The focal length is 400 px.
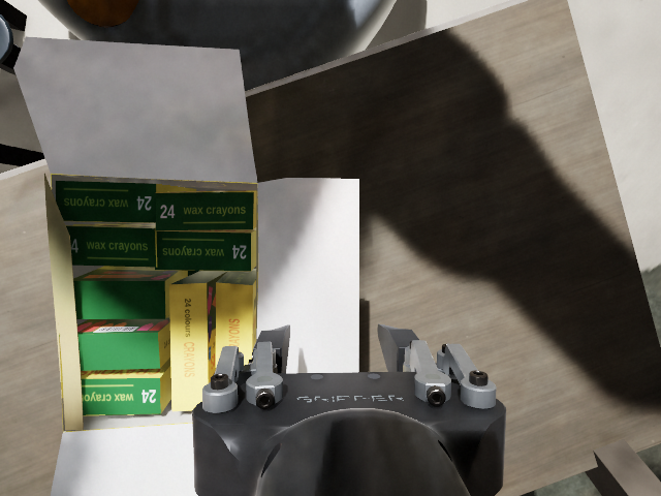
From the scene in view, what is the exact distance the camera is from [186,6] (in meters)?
0.501

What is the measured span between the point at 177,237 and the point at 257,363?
178 mm

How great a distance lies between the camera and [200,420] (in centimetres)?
11.0

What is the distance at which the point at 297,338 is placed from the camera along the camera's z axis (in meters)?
0.266

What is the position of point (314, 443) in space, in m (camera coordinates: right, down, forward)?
(-0.003, 0.040, 0.081)

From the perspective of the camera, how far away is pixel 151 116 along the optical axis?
0.829 ft

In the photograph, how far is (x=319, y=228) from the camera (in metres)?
0.248

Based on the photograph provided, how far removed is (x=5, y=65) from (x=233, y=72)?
0.454m

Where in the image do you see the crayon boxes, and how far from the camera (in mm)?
(208, 218), 279 mm

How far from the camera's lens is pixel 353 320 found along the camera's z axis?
0.784 ft

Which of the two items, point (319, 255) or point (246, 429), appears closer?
point (246, 429)

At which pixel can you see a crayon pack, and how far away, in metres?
(138, 209), 0.280 metres

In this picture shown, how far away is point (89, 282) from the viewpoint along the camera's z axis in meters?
0.285

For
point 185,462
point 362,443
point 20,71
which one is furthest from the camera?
point 185,462

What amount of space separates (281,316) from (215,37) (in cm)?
40.9

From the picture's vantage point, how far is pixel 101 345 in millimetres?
286

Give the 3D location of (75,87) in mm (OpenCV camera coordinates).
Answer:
(-157, -99, 245)

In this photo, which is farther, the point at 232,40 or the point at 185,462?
the point at 232,40
